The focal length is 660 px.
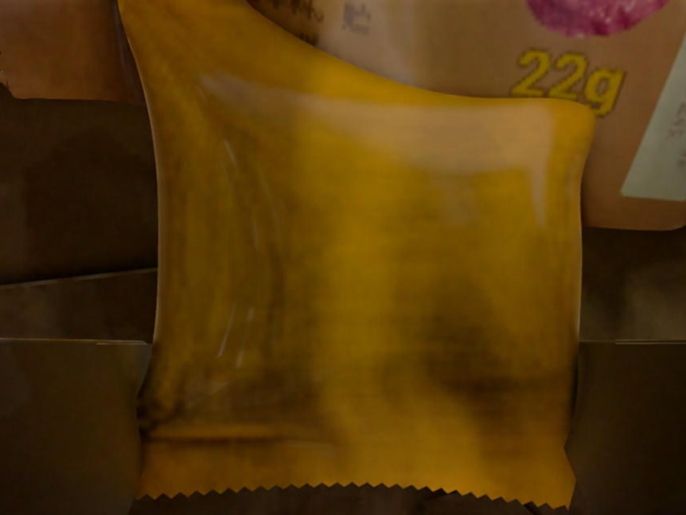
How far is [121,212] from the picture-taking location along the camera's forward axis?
0.155m

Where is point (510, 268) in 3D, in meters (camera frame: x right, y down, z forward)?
(0.020, 0.001, 0.081)

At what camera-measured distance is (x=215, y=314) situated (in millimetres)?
82

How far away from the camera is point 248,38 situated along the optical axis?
8.0 centimetres

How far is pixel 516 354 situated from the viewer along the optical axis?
86 mm

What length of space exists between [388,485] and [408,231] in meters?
0.048

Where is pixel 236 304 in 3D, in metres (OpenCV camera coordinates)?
(-0.013, 0.006, 0.081)

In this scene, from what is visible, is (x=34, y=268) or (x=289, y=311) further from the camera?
(x=34, y=268)

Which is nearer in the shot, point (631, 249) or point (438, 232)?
point (438, 232)

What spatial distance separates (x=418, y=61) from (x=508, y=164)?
0.052ft

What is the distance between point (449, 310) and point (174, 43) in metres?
0.046

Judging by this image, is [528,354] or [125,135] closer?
[528,354]

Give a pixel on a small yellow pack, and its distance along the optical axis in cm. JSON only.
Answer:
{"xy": [427, 310], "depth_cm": 8.2}

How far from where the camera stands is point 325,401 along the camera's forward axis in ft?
0.292

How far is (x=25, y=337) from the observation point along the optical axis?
0.150 meters

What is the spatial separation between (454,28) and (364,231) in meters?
0.025

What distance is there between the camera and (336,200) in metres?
0.077

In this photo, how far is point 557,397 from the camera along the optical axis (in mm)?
92
